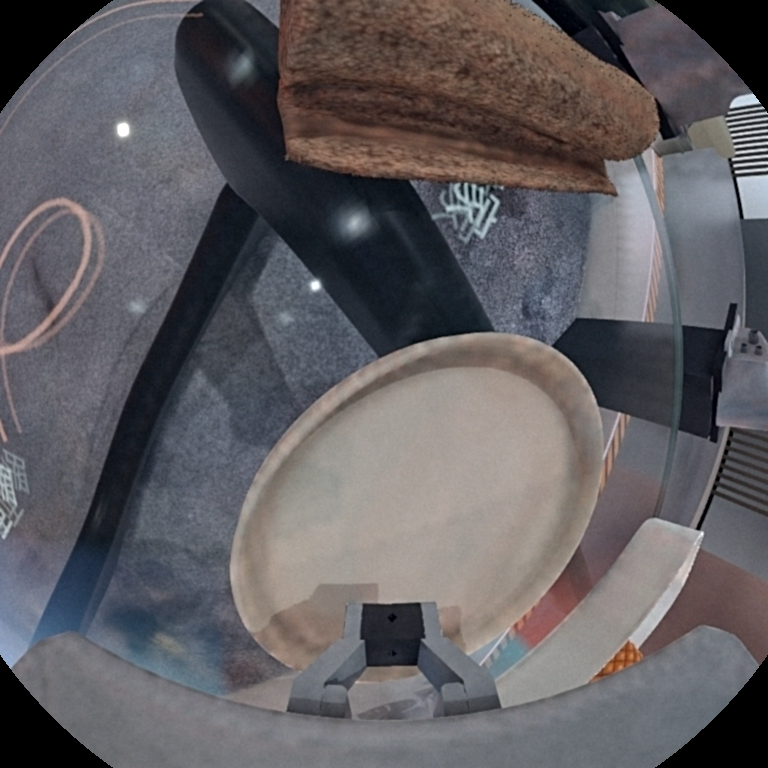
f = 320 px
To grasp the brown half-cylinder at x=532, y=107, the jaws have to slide right.
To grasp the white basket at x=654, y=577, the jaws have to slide right.
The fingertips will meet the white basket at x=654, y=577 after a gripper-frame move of 26.5 cm right, 13.1 cm down and 8.3 cm forward.
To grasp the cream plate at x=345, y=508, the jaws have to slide left.
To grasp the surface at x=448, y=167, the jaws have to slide right.
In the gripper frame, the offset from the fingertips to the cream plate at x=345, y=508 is 1.7 cm left, 2.4 cm up and 3.1 cm forward.
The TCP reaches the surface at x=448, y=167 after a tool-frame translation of 2.3 cm right, 15.8 cm up and 4.4 cm forward.
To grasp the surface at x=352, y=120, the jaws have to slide left.
